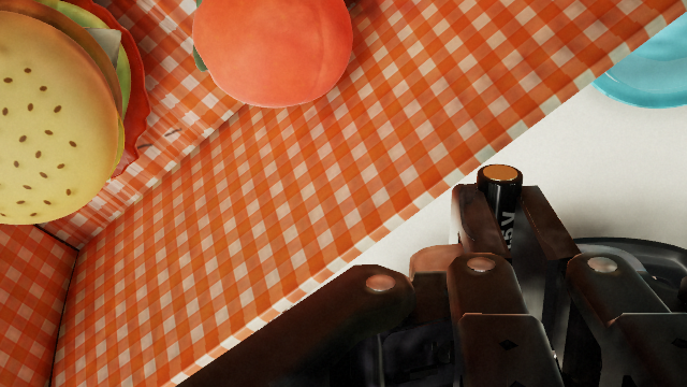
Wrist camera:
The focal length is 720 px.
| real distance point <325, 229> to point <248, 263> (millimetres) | 30 |
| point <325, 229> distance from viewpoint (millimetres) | 215 |
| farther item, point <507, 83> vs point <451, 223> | point <507, 83> |
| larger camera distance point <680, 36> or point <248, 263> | point <680, 36> |
